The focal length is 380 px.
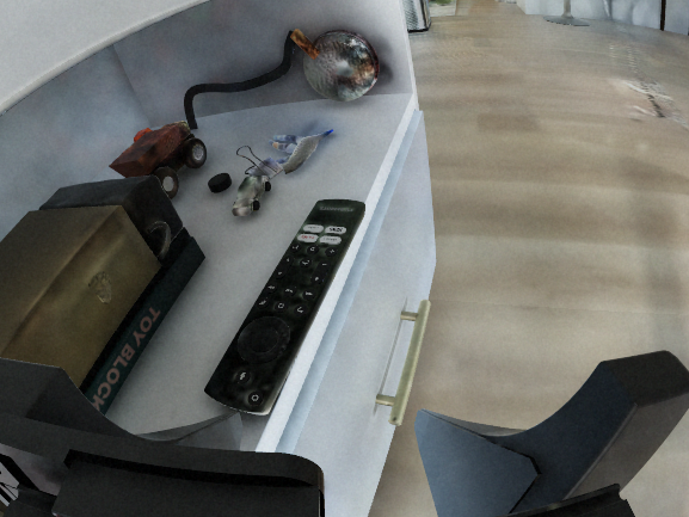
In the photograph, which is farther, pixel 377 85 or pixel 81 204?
pixel 377 85

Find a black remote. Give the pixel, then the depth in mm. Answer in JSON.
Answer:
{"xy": [248, 361], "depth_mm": 182}

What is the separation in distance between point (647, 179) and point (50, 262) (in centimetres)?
121.7

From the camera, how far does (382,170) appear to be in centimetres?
31.8

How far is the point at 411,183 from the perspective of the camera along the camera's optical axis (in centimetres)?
38.8

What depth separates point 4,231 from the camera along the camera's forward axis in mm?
356

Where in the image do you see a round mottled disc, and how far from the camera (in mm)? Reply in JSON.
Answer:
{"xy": [354, 72], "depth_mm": 396}

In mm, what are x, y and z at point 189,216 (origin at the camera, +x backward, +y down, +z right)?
(-326, -38, -140)

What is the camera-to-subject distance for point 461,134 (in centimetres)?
113.8

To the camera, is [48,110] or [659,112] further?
[659,112]

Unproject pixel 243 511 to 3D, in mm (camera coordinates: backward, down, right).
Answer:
(-31, 25, -10)

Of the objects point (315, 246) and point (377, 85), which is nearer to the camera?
point (315, 246)

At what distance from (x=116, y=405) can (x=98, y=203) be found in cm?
13.0

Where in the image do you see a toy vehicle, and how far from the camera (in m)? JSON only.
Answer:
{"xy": [147, 151], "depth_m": 0.321}

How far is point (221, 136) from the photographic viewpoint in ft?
1.48

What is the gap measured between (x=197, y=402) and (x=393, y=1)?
1.350 ft

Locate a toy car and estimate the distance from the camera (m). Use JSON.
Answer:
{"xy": [251, 192], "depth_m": 0.302}

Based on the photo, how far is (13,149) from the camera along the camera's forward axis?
354 mm

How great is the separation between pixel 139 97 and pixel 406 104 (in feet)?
1.46

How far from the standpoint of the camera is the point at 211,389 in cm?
17.4

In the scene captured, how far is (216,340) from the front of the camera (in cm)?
21.6
